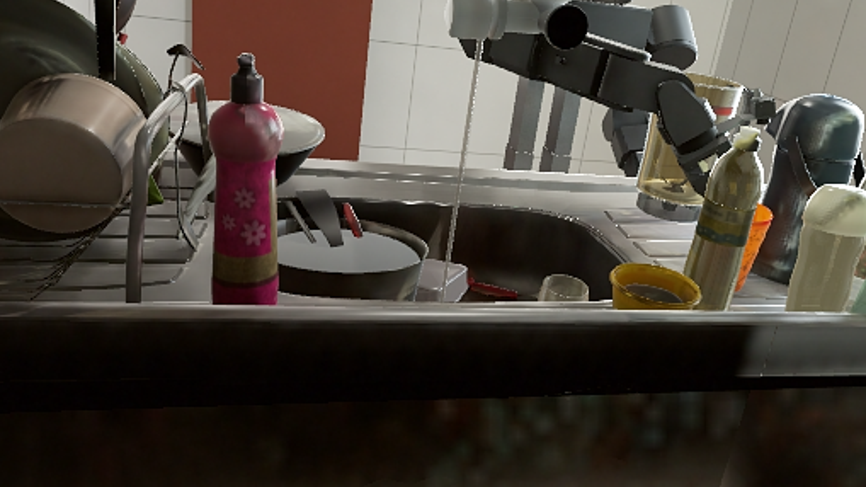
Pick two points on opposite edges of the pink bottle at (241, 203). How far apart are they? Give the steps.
Actual span ≈ 5.5 cm
Edge pixels: (214, 203), (275, 203)
Span in the image = 275 - 214 = 61 px
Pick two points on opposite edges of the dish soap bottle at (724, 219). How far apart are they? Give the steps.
Actual span ≈ 5.7 cm
Edge pixels: (699, 212), (749, 226)
Span in the image = sqrt((749 - 699)^2 + (226 - 212)^2) = 52 px
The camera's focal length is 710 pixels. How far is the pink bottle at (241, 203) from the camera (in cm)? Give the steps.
Depth = focal length * actual span / span in the image = 710 * 5.5 / 61 = 64.0 cm
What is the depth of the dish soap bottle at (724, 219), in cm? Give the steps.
Depth = focal length * actual span / span in the image = 710 * 5.7 / 52 = 77.8 cm
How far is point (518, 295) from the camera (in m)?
1.187
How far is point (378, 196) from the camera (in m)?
1.150
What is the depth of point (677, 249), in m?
1.090
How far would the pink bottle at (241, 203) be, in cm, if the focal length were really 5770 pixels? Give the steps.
Depth = focal length * actual span / span in the image = 5770 * 5.5 / 61 = 520.2 cm
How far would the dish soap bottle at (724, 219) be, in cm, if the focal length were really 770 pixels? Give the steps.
Depth = focal length * actual span / span in the image = 770 * 5.7 / 52 = 84.4 cm
